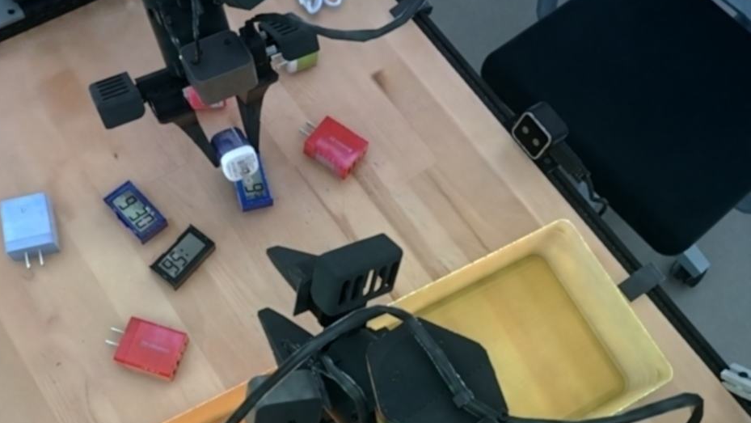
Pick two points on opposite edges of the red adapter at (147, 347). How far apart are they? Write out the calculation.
Physical size: about 5.9 cm
Edge pixels: (121, 339), (182, 358)
Size in the image = sqrt((182 - 121)^2 + (358 - 339)^2) = 64 px
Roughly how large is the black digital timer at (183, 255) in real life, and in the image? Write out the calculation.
Physical size: about 6.2 cm
Edge pixels: (160, 280), (204, 234)
Size in the image = sqrt((204 - 160)^2 + (280 - 234)^2) = 64 px
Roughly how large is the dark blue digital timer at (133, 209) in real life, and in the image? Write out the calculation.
Physical size: about 6.3 cm
Edge pixels: (114, 189), (156, 234)
Size in the image = sqrt((156 - 114)^2 + (234 - 189)^2) = 62 px
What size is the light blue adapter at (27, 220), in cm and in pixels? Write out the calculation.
Physical size: about 6.0 cm
Edge pixels: (23, 196), (34, 257)
Size in the image = sqrt((34 - 23)^2 + (257 - 196)^2) = 62 px
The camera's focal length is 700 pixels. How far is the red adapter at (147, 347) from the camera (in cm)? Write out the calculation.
Distance from the camera = focal length * physical size / size in the image = 700 * 5.9 / 64 = 64.5 cm
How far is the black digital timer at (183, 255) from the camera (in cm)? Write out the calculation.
Distance from the camera = focal length * physical size / size in the image = 700 * 6.2 / 64 = 67.8 cm
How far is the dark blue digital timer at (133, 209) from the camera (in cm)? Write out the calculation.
Distance from the camera = focal length * physical size / size in the image = 700 * 6.3 / 62 = 71.1 cm
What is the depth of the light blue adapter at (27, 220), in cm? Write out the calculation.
Distance from the camera = focal length * physical size / size in the image = 700 * 6.0 / 62 = 67.7 cm
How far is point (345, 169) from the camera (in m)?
0.726
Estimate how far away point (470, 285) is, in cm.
71.7
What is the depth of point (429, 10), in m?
0.847
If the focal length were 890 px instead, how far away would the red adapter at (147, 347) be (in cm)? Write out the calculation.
Distance from the camera = focal length * physical size / size in the image = 890 * 5.9 / 64 = 82.0 cm
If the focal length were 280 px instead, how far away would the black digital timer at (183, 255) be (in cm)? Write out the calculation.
Distance from the camera = focal length * physical size / size in the image = 280 * 6.2 / 64 = 27.1 cm
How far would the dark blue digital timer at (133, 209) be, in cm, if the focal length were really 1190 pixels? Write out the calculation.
Distance from the camera = focal length * physical size / size in the image = 1190 * 6.3 / 62 = 120.9 cm
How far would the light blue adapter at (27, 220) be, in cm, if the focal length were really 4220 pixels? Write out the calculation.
Distance from the camera = focal length * physical size / size in the image = 4220 * 6.0 / 62 = 408.4 cm
